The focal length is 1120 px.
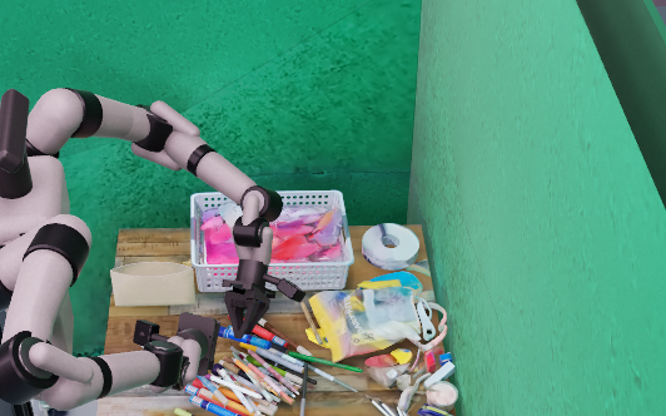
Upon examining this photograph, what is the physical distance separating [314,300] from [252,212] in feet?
1.089

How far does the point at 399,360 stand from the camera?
2237 mm

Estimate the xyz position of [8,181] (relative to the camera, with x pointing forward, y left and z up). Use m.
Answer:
(1.820, 0.531, 0.044)

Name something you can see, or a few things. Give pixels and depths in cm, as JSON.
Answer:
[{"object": "pouch", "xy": [142, 281], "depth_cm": 226.8}, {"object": "white plastic basket", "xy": [337, 206], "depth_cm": 251.5}, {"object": "zip bag", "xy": [374, 325], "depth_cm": 224.9}, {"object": "white tape roll", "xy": [369, 241], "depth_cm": 247.4}]

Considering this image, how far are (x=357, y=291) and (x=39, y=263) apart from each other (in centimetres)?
83.1

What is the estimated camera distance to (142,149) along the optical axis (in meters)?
2.195

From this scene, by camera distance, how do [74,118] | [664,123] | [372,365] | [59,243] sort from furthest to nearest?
[372,365] > [74,118] > [59,243] > [664,123]

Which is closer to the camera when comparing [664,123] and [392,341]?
[664,123]

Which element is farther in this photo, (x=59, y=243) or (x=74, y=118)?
(x=74, y=118)

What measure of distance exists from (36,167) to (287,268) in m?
0.608

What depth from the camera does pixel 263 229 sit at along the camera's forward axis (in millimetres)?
2069

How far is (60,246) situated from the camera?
5.501 feet

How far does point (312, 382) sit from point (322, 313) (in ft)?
0.545

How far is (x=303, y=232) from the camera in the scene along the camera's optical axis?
7.952 ft

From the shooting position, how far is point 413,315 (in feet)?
7.472

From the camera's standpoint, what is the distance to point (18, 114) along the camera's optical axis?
1798 mm

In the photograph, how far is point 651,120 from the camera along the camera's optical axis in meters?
1.263

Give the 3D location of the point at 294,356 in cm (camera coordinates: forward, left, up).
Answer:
(223.3, 7.6, -29.5)
